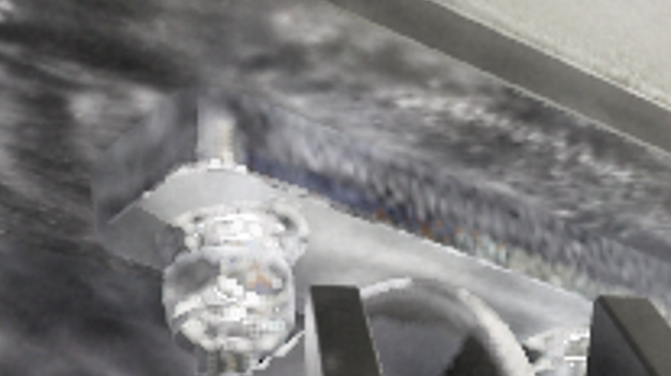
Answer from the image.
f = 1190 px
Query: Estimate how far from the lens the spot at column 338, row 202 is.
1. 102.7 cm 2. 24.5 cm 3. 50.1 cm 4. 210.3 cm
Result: 2
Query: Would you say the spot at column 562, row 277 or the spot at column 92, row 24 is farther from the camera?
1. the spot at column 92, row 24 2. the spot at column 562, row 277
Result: 2
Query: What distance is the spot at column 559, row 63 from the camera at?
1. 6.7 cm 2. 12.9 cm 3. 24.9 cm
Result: 3
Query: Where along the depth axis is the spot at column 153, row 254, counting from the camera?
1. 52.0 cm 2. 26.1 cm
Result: 2
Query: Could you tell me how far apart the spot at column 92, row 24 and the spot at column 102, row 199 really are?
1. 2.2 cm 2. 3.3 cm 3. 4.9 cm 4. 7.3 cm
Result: 3
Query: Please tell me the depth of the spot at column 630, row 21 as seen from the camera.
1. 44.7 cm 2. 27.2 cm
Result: 2
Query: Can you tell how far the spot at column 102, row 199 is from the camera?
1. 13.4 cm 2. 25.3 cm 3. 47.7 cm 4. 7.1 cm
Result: 2
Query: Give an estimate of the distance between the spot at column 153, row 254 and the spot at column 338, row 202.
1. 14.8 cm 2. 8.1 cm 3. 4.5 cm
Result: 3
